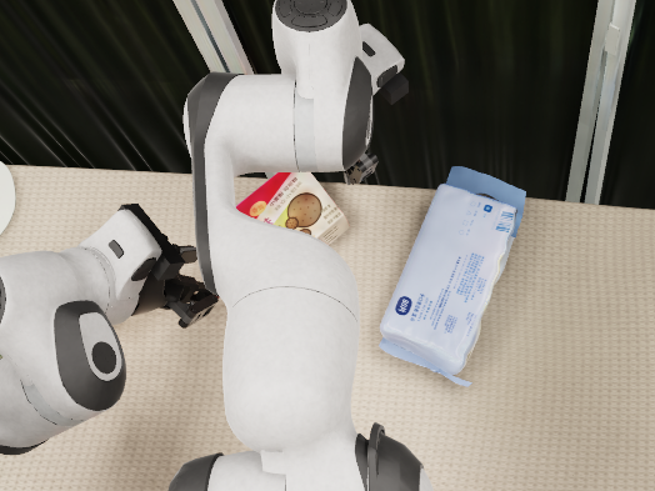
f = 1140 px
1. camera to the light blue wet wipes pack at (460, 295) distance pls
I need it in feet.
4.3 feet
2. Along the viewing direction, how far away is the spot at pixel (361, 166) in feet?
4.2 feet
3. Say which is more distant from the camera: the spot at pixel (345, 426) or the spot at pixel (509, 234).
The spot at pixel (509, 234)
4. checking depth order, the spot at pixel (41, 316) or the spot at pixel (351, 191) nearer the camera?
The spot at pixel (41, 316)
5. From this vantage point, how far off is the spot at pixel (170, 401) in feet?
4.6 feet
6. Where along the depth axis is the spot at pixel (205, 351), counting from the camera in feet?
4.6 feet
7. what is distance between the light blue wet wipes pack at (460, 295) and the spot at pixel (509, 234)
I need it in feet.
0.3 feet
